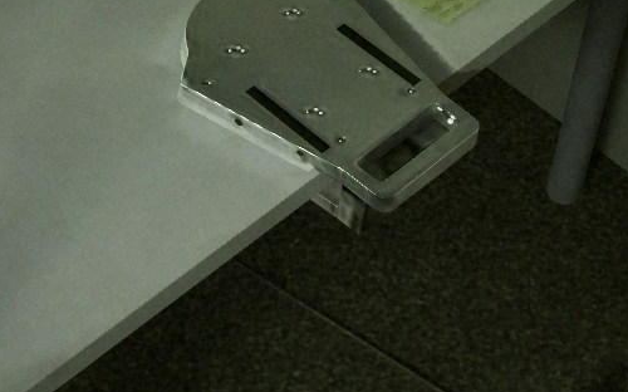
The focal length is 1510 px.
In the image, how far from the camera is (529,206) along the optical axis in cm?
207.2

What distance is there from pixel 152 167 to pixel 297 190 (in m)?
0.12

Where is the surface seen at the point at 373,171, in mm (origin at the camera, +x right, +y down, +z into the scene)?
(51, -21, 1290)

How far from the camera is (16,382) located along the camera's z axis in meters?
1.16

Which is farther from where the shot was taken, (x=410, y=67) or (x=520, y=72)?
(x=520, y=72)

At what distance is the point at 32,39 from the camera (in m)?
1.38

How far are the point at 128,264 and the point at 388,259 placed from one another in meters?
0.83

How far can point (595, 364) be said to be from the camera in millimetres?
1917

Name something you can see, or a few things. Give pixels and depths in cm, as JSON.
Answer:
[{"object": "metal plate", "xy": [328, 78], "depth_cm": 132.7}]

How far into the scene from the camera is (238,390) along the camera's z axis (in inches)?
74.16

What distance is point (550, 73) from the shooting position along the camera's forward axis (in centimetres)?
212.3

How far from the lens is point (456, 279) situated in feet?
6.54

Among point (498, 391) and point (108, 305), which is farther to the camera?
point (498, 391)

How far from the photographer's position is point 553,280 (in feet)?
6.55

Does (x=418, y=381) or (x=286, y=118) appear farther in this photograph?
(x=418, y=381)

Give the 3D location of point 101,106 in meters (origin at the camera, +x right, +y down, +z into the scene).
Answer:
(-0.187, -0.079, 1.329)

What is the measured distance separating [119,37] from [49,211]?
205mm

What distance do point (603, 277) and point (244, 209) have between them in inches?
34.17
